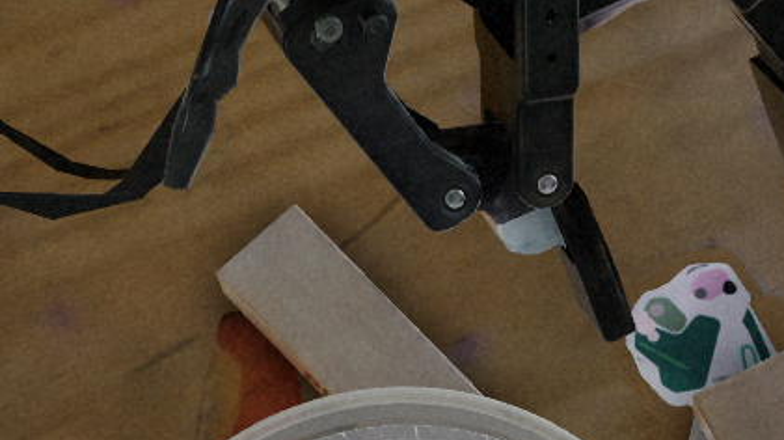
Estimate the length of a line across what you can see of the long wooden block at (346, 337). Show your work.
True size ≈ 2.6 cm
Edges: (305, 378), (387, 298)
Size in the image = √((387 - 305)² + (378 - 298)²) = 115 px
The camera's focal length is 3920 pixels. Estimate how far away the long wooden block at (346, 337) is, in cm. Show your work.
Depth = focal length · true size / size in the image = 3920 · 2.6 / 115 = 88.6 cm
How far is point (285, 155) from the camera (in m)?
0.915
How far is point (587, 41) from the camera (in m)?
0.922
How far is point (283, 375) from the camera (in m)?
0.897
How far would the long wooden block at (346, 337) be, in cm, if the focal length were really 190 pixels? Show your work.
Depth = focal length · true size / size in the image = 190 · 2.6 / 115 = 4.3 cm
